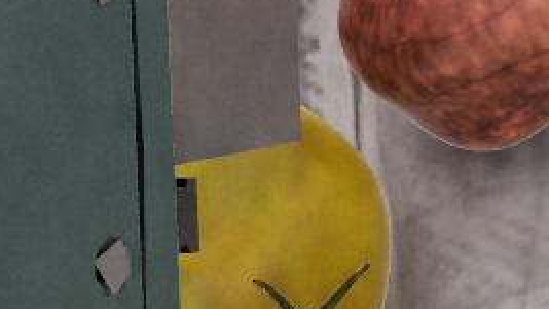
3D dist point (508, 36) to point (181, 77) = 6.1 cm
distance from camera to point (543, 21) = 60.8 cm
distance camera to point (508, 36) = 60.8 cm
